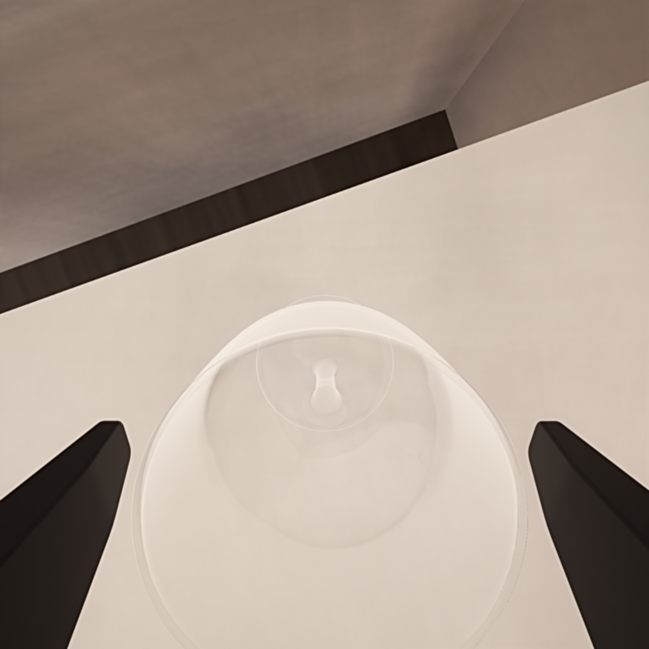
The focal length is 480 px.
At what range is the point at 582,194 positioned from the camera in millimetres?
189

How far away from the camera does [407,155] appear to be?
889 millimetres

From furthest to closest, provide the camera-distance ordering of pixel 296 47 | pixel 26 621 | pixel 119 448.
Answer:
pixel 296 47 → pixel 119 448 → pixel 26 621

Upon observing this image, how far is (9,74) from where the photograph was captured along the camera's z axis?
0.36 metres

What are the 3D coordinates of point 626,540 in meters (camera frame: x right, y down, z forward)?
(0.046, 0.033, 0.073)

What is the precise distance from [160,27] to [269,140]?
0.35 meters

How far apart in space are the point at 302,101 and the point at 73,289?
498 mm

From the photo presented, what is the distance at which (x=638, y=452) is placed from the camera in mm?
198

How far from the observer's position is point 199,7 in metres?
0.36

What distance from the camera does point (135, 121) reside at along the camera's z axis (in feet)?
1.64

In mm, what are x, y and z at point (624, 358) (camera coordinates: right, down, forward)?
(122, 14, 195)

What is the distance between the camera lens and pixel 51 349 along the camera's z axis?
0.635 feet

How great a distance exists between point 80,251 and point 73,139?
1.515 ft

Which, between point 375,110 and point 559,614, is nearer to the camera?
point 559,614

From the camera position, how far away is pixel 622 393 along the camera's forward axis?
196mm

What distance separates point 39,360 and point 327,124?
2.080ft

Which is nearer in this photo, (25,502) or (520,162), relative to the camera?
(25,502)
